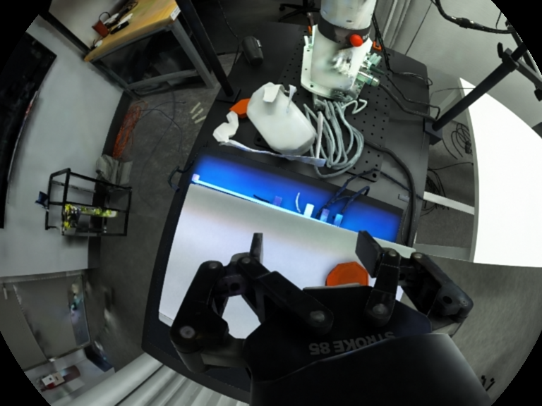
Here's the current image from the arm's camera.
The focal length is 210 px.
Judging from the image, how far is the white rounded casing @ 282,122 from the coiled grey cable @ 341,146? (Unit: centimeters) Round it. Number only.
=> 14
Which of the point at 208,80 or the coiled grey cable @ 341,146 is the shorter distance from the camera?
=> coiled grey cable @ 341,146
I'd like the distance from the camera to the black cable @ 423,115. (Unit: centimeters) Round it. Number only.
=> 40
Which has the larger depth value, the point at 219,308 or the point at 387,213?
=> point at 387,213
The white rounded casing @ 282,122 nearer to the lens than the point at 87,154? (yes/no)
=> Yes
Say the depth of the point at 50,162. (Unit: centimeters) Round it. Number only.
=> 85
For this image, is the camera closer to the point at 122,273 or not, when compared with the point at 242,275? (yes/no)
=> No
